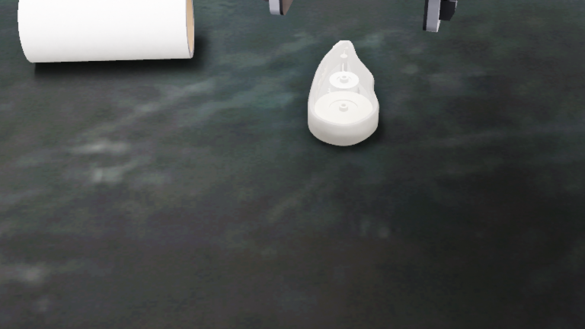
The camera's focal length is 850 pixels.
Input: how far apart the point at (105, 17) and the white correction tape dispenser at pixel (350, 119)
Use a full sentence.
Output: The vector from the point at (105, 17) to the white correction tape dispenser at pixel (350, 119) has a length of 16.1 cm.
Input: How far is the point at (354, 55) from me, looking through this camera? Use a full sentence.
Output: The estimated depth of the point at (354, 55) from the camera is 51.0 cm.
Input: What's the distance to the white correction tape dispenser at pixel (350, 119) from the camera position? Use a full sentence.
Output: From where the picture was taken, the white correction tape dispenser at pixel (350, 119) is about 46.3 cm away.
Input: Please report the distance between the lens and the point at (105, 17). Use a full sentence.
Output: The point at (105, 17) appears at a camera distance of 50.4 cm.
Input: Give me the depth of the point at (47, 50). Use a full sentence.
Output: The point at (47, 50) appears at a camera distance of 51.2 cm.
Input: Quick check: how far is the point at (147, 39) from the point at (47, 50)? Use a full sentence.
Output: The distance of the point at (147, 39) from the point at (47, 50) is about 6.1 cm.
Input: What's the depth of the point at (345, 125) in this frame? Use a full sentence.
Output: In camera coordinates, the point at (345, 125) has a depth of 45.9 cm.
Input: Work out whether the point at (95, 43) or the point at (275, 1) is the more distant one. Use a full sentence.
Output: When the point at (95, 43) and the point at (275, 1) are compared by camera distance, the farther is the point at (95, 43).
